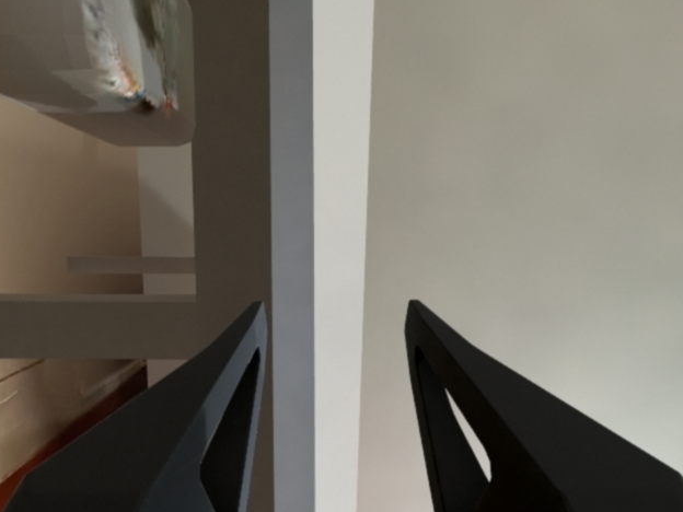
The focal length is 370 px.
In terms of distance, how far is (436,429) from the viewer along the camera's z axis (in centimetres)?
10.0

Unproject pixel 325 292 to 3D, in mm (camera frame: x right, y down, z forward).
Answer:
(-6, 12, 124)

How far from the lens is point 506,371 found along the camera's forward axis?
76 millimetres

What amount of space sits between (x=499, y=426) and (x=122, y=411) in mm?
64

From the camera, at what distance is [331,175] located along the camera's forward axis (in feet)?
0.379

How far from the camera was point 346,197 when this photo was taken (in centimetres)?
11.7

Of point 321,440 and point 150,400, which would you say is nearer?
point 150,400

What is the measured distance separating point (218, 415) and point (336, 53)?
0.098 m

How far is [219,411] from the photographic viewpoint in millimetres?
73

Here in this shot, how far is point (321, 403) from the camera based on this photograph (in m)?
0.134

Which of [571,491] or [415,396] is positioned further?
[415,396]

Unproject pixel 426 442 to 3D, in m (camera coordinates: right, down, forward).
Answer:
(0.023, 0.052, 0.102)

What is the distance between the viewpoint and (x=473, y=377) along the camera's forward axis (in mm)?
74

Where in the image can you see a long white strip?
(345,267)

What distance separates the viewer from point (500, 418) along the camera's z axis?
62 millimetres

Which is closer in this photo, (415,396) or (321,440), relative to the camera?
(415,396)

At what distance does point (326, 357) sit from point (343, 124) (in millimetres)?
76

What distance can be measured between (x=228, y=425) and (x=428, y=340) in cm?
5.9
